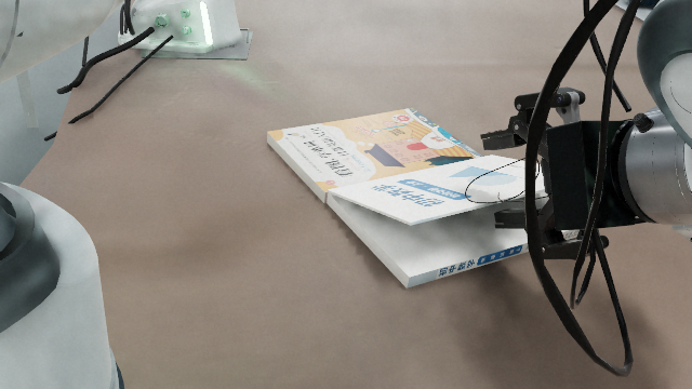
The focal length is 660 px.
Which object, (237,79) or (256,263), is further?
(237,79)

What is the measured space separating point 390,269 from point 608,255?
237 millimetres

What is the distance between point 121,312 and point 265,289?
0.418 feet

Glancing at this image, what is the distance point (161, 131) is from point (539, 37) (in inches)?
33.88

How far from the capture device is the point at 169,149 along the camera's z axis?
845 millimetres

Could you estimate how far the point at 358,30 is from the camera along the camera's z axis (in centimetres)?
135.5

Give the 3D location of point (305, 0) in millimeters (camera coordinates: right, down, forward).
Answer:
(-95, -455, 1544)

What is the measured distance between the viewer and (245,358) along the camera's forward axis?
1.749 ft

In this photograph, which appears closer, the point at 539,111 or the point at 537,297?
the point at 539,111

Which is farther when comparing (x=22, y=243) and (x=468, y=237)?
(x=468, y=237)

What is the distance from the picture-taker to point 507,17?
1510 mm

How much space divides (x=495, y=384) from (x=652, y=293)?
219 millimetres

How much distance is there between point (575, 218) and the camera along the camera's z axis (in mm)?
481

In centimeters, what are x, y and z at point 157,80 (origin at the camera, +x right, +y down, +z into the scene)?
(-30.1, -18.2, 105.1)

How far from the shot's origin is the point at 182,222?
701mm

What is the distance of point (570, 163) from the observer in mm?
482

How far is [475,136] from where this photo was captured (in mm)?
933

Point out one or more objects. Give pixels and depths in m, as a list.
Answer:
- orange book (317, 148): 0.836 m
